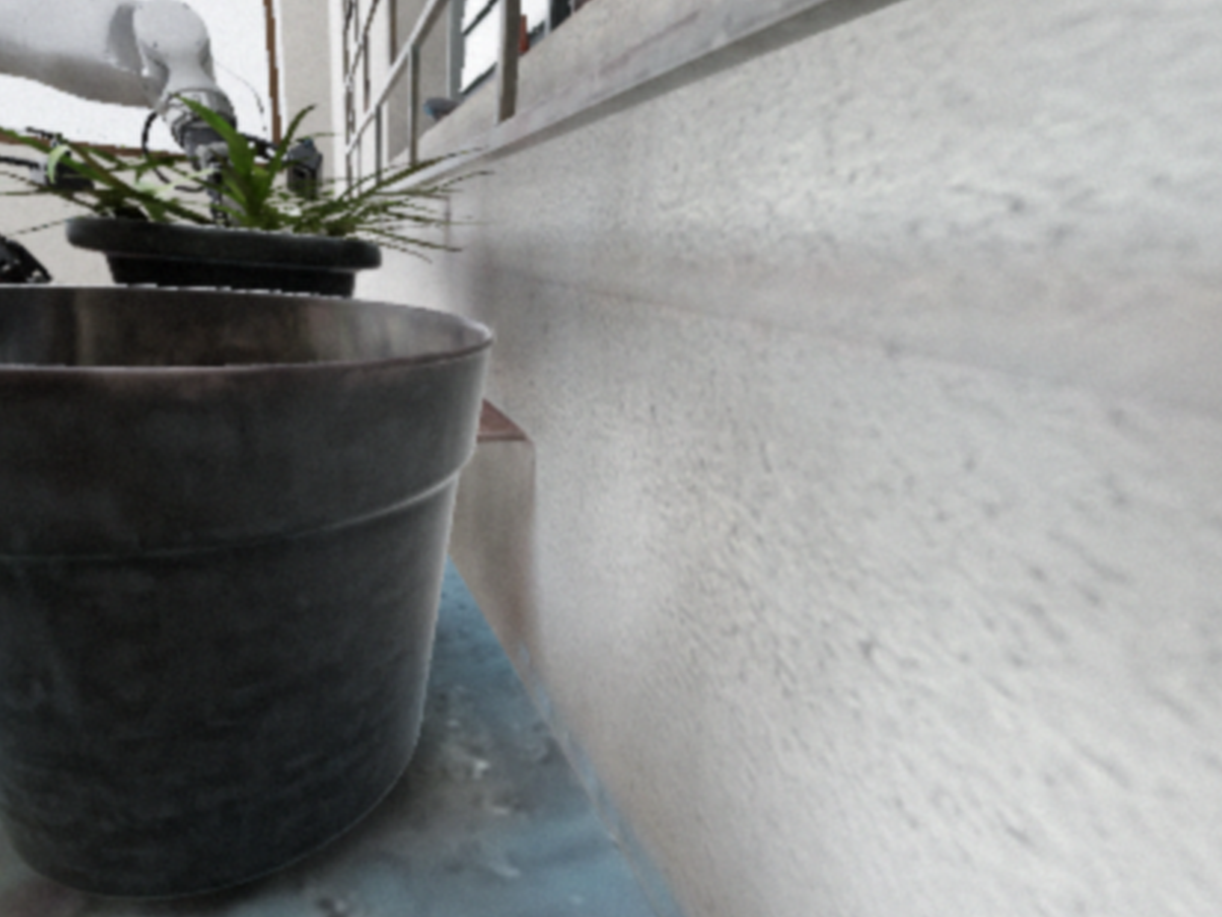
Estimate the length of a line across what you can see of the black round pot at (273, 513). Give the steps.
Physical size ≈ 17.9 cm
Edge pixels: (79, 893), (97, 284)
Size in the image = √((97 − 79)² + (893 − 284)²) = 609 px
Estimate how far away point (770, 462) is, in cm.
25.3
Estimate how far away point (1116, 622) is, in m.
0.145
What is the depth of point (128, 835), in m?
0.141
